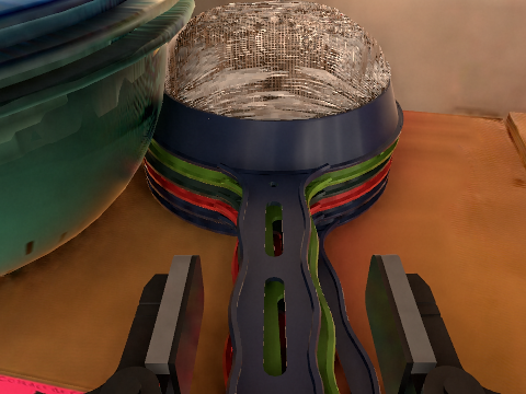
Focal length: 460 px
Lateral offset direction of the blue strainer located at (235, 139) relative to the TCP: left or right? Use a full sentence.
Relative to my fingers, the blue strainer located at (235, 139) is on my left.
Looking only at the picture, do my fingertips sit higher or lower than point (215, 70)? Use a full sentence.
The fingertips are lower in the picture.
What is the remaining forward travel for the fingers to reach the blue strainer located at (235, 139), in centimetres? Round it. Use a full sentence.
Only counting the approach direction, the blue strainer located at (235, 139) is forward of the fingertip plane by 9 centimetres.
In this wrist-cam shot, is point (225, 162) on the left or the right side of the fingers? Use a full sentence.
To line up with point (225, 162), the gripper must shift left.
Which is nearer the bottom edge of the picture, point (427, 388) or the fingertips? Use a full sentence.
Point (427, 388) is nearer the bottom of the picture than the fingertips.
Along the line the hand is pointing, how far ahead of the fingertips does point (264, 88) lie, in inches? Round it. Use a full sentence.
Projected onto the approach axis, the distance from the fingertips to point (264, 88) comes to 4 inches.
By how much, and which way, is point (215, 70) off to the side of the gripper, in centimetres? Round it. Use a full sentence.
Measured sideways from the fingers, the position of point (215, 70) is 3 centimetres to the left.
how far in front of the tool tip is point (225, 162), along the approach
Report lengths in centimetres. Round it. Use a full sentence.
The approach depth from the fingertips to point (225, 162) is about 9 centimetres.
